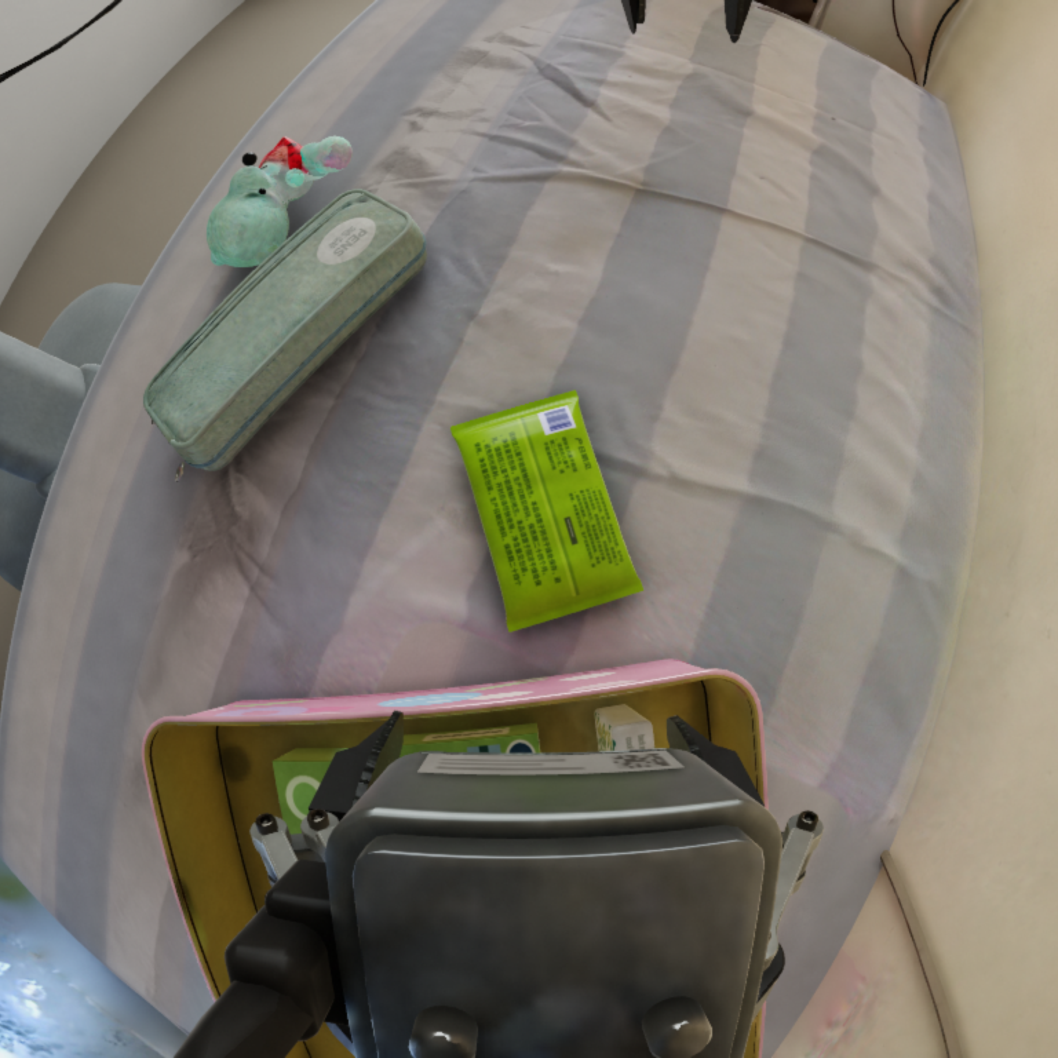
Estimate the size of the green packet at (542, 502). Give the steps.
True span: about 10.9 cm
Edge pixels: (513, 408), (576, 611)
Span in the image = sqrt((576 - 513)^2 + (611 - 408)^2) = 213 px
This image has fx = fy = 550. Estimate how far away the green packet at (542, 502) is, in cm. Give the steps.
Depth = focal length * true span / span in the image = 550 * 10.9 / 213 = 28.1 cm
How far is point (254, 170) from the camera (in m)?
0.27
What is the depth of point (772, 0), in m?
0.43
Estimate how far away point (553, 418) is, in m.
0.27
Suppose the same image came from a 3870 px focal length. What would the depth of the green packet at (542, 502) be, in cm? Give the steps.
Depth = focal length * true span / span in the image = 3870 * 10.9 / 213 = 198.0 cm
